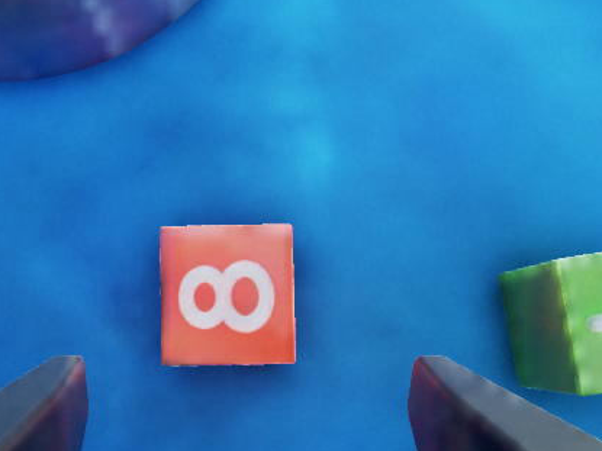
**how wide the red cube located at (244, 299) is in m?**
0.029 m

